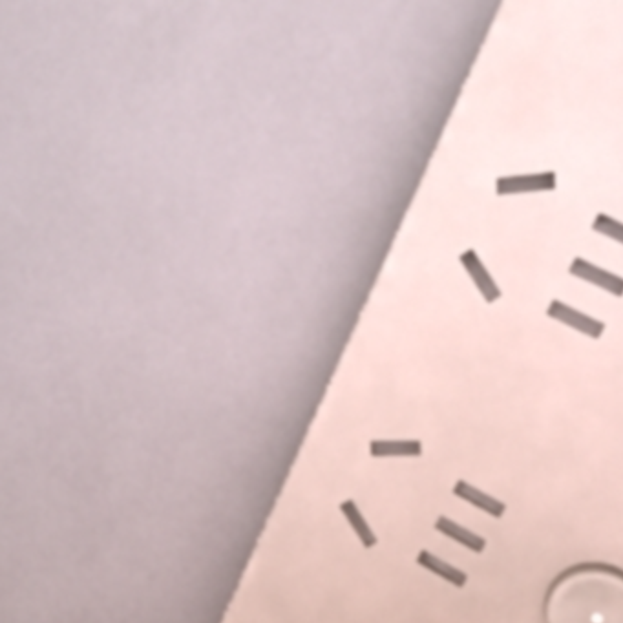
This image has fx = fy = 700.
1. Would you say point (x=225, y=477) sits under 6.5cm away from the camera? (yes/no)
no
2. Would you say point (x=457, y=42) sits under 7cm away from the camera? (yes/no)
no
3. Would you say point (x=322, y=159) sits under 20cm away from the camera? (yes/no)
yes
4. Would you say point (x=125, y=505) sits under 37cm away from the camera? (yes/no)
yes
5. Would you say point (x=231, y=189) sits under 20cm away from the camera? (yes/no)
yes
